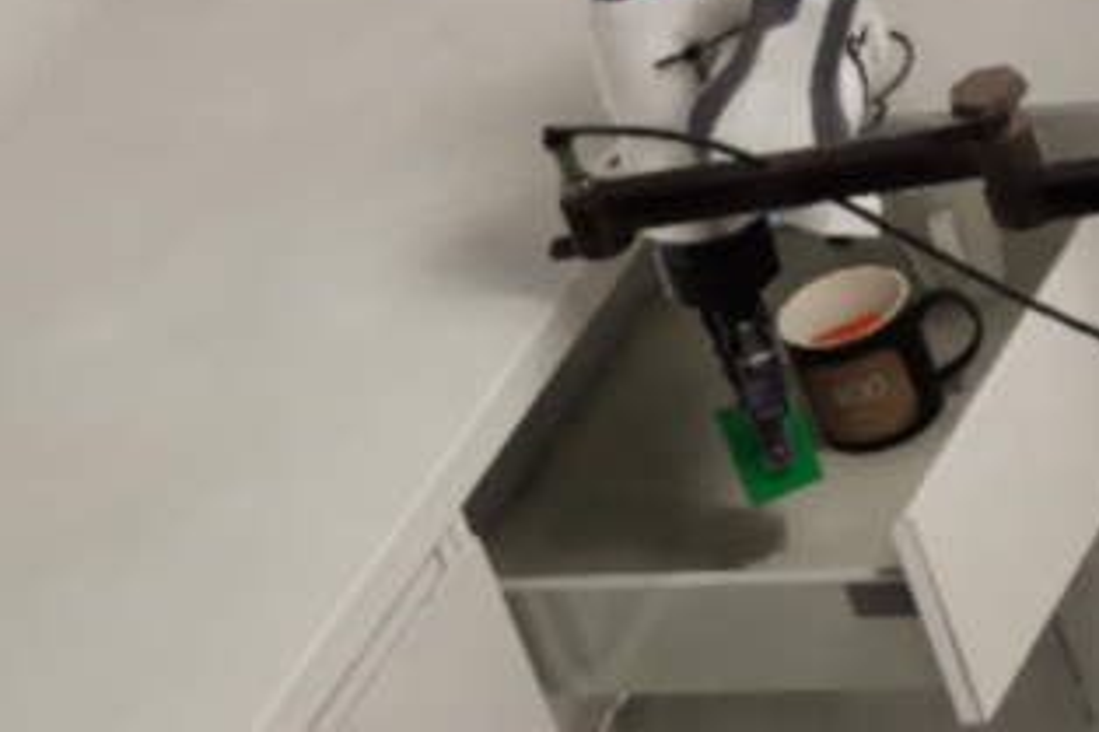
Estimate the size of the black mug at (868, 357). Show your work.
Actual size: about 12.6 cm
Edge pixels: (801, 385), (979, 313)
Apparent size = sqrt((979 - 801)^2 + (385 - 313)^2) = 192 px
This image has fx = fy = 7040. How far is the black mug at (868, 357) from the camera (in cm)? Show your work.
Distance = focal length * actual size / apparent size = 7040 * 12.6 / 192 = 462.0 cm
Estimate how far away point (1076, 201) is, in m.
3.44
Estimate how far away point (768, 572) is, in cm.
439.5
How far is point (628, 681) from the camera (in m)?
4.48
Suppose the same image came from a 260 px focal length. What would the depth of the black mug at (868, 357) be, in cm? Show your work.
Distance = focal length * actual size / apparent size = 260 * 12.6 / 192 = 17.1 cm
